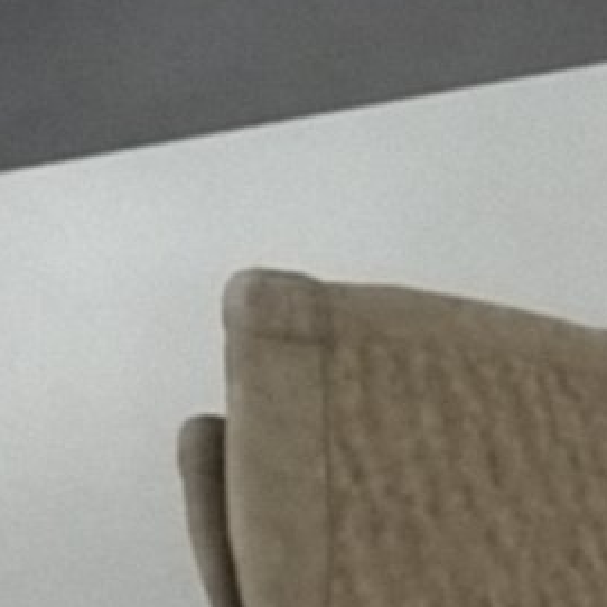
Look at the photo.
From this vantage point, how far off is pixel (173, 251)? Use cm.

40.6 centimetres

Distance of pixel (260, 543) from the lens? Use cm.

16.8 centimetres

Which object, pixel (110, 482) or pixel (328, 366), has more distance to the camera?

pixel (110, 482)

Tell me the distance between pixel (328, 366) and pixel (260, 543). Use cm.

3.6 centimetres

Could you estimate how far pixel (90, 269) is from the camera? Use cm.

41.5 centimetres

Depth estimate for pixel (108, 72), please. Use cm.

164.5 centimetres

From where this photo was taken, how far away is pixel (316, 314)? Use cm.

19.4 centimetres

